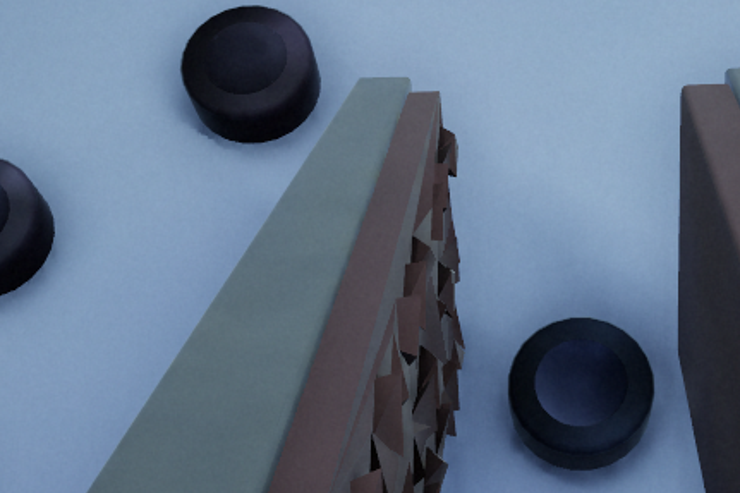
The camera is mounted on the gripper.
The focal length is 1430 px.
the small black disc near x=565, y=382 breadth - 0.4 inches
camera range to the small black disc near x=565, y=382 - 4.1 inches
